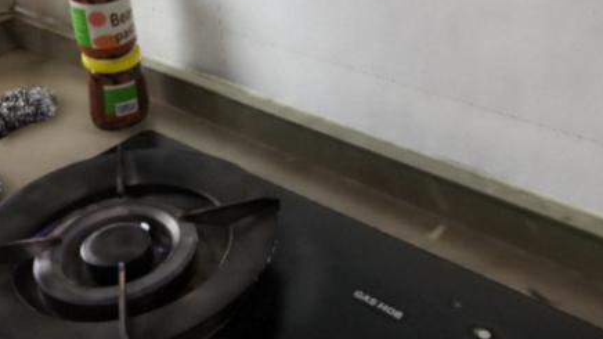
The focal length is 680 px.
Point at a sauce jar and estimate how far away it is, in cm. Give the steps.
Location: (89, 6)
Edge pixels: (81, 54), (138, 44)
Apparent size = sqrt((138 - 81)^2 + (54 - 44)^2) = 58 px
Physical size ≈ 6.1 cm
Depth = focal length * physical size / apparent size = 680 * 6.1 / 58 = 71.5 cm
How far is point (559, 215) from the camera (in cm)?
56.0
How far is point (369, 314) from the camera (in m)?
0.52
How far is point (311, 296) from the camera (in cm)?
53.9
